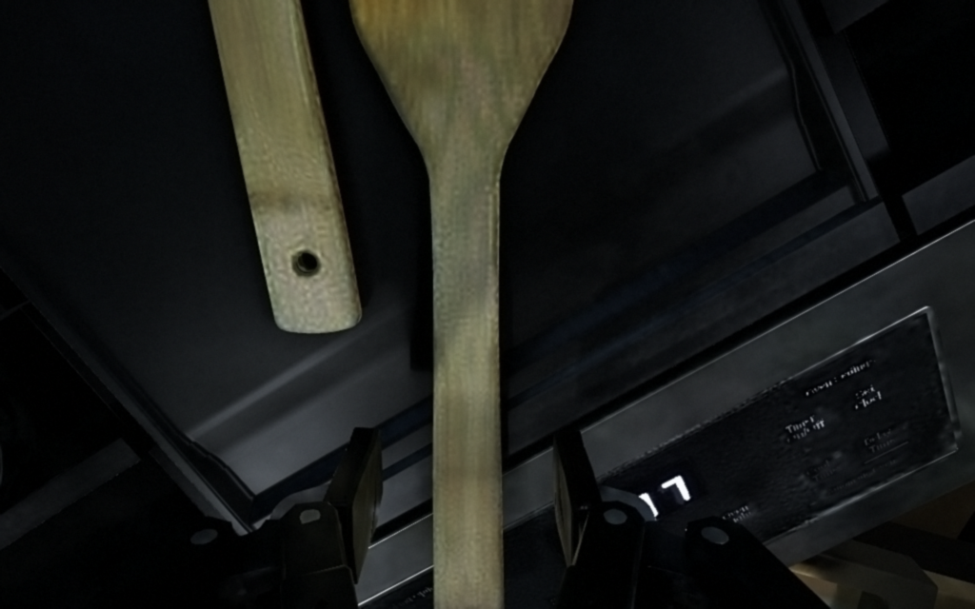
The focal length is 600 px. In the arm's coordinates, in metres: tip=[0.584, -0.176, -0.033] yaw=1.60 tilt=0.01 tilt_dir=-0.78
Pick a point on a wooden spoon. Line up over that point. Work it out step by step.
Wooden spoon: at (280, 68)
Where the gripper would land: (469, 431)
Error right in the image ≈ -0.048 m
Error up in the image ≈ 0.105 m
Image right, in the arm's axes = (cos(yaw), sin(yaw)) = (cos(1.60), sin(1.60)) = (-0.029, 1.000)
Image up, in the arm's axes = (-sin(yaw), cos(yaw)) = (-1.000, -0.029)
Move = error right · image right + error up · image up = -0.048 · (-0.029, 1.000) + 0.105 · (-1.000, -0.029) = (-0.104, -0.051) m
Target = tip + move = (0.584, -0.176) + (-0.104, -0.051) = (0.480, -0.227) m
Length of the move = √((-0.104)² + (-0.051)²) = 0.116 m
Lined up before moving (within 0.02 m)? 0.116 ≥ 0.02, so no
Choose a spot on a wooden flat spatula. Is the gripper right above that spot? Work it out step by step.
Wooden flat spatula: at (464, 81)
Where the gripper would land: (469, 431)
Error right in the image ≈ 0.000 m
Error up in the image ≈ 0.102 m
Image right, in the arm's axes = (cos(yaw), sin(yaw)) = (cos(1.60), sin(1.60)) = (-0.029, 1.000)
Image up, in the arm's axes = (-sin(yaw), cos(yaw)) = (-1.000, -0.029)
Move = error right · image right + error up · image up = 0.000 · (-0.029, 1.000) + 0.102 · (-1.000, -0.029) = (-0.102, -0.003) m
Target = tip + move = (0.584, -0.176) + (-0.102, -0.003) = (0.482, -0.179) m
Length of the move = √((-0.102)² + (-0.003)²) = 0.102 m
Lined up (within 0.02 m)? 0.102 ≥ 0.02, so no
